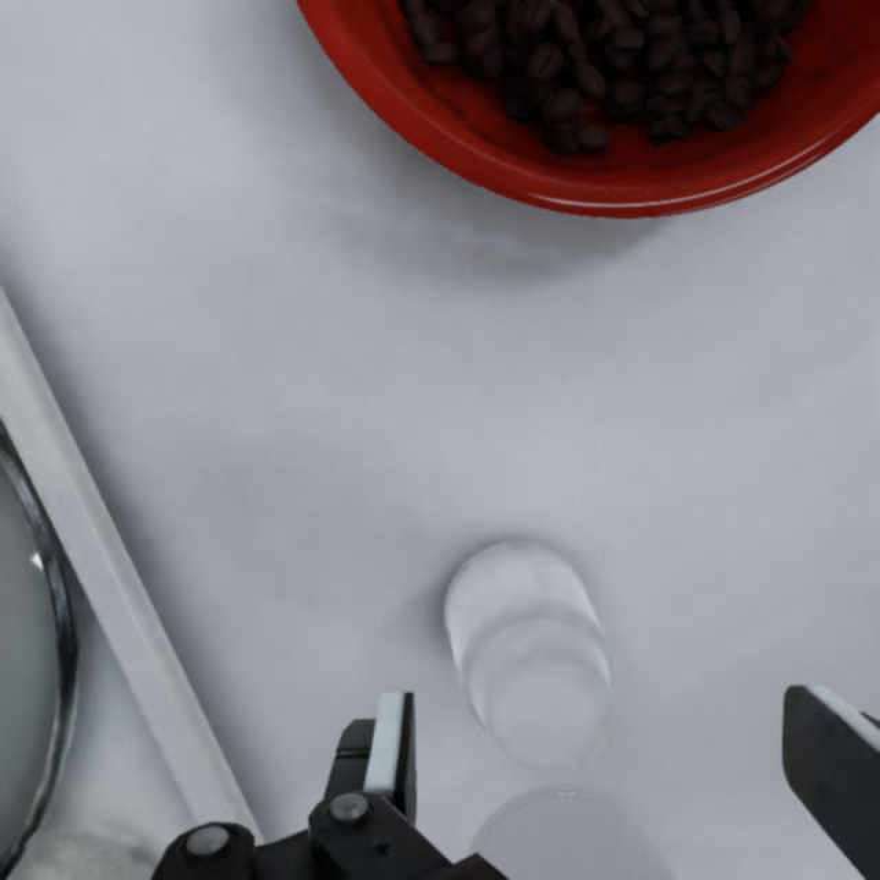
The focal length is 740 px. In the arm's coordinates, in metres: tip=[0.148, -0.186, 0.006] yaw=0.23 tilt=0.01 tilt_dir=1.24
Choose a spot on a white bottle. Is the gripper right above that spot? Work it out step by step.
White bottle: at (514, 652)
Where the gripper would land: (582, 698)
Error right in the picture ≈ -0.014 m
Error up in the picture ≈ 0.009 m
Picture right, in the arm's axes = (cos(yaw), sin(yaw)) = (cos(0.23), sin(0.23)) = (0.974, 0.228)
Picture up, in the arm's axes = (-sin(yaw), cos(yaw)) = (-0.228, 0.974)
Move = error right × picture right + error up × picture up = -0.014 × (0.974, 0.228) + 0.009 × (-0.228, 0.974) = (-0.016, 0.006) m
Goal = tip + move = (0.148, -0.186) + (-0.016, 0.006) = (0.132, -0.180) m
Length of the move = √((-0.016)² + 0.006²) = 0.017 m
Lined up (within 0.02 m)? 0.017 < 0.02, so yes
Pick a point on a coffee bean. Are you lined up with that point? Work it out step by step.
Coffee bean: at (480, 19)
Where the gripper would land: (582, 698)
Error right in the picture ≈ -0.017 m
Error up in the picture ≈ 0.163 m
Picture right, in the arm's axes = (cos(yaw), sin(yaw)) = (cos(0.23), sin(0.23)) = (0.974, 0.228)
Picture up, in the arm's axes = (-sin(yaw), cos(yaw)) = (-0.228, 0.974)
Move = error right × picture right + error up × picture up = -0.017 × (0.974, 0.228) + 0.163 × (-0.228, 0.974) = (-0.054, 0.155) m
Goal = tip + move = (0.148, -0.186) + (-0.054, 0.155) = (0.094, -0.031) m
Length of the move = √((-0.054)² + 0.155²) = 0.164 m
Lined up (within 0.02 m)? 0.164 ≥ 0.02, so no
